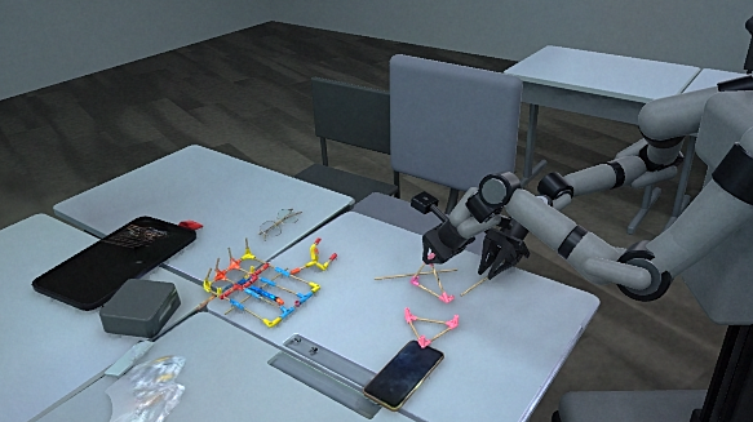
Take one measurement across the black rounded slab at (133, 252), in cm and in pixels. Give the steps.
True size: about 34.6 cm
Edges: (56, 299), (178, 226)
Size in pixels = sqrt((178 - 56)^2 + (299 - 226)^2) = 142 px
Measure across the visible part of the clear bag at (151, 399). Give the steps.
True size: about 13.0 cm
Edges: (108, 395), (179, 402)
Size in pixels = sqrt((179 - 108)^2 + (402 - 395)^2) = 71 px
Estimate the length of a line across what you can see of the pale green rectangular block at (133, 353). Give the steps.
True size: about 10.0 cm
Edges: (109, 376), (149, 340)
Size in pixels = sqrt((149 - 109)^2 + (376 - 340)^2) = 54 px
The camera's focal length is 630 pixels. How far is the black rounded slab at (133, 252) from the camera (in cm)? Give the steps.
Distance from the camera = focal length * true size / size in pixels = 630 * 34.6 / 142 = 153.5 cm
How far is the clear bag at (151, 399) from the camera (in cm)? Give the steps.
Distance from the camera = focal length * true size / size in pixels = 630 * 13.0 / 71 = 115.4 cm
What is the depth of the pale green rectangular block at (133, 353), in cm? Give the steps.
Distance from the camera = focal length * true size / size in pixels = 630 * 10.0 / 54 = 116.7 cm
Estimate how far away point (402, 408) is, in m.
1.094
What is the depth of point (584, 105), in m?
2.588
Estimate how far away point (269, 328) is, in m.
1.284
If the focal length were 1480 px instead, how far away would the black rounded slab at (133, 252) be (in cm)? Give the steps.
Distance from the camera = focal length * true size / size in pixels = 1480 * 34.6 / 142 = 360.6 cm
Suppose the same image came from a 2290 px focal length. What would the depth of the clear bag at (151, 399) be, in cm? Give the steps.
Distance from the camera = focal length * true size / size in pixels = 2290 * 13.0 / 71 = 419.3 cm
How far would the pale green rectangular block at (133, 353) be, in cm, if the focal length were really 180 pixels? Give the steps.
Distance from the camera = focal length * true size / size in pixels = 180 * 10.0 / 54 = 33.3 cm
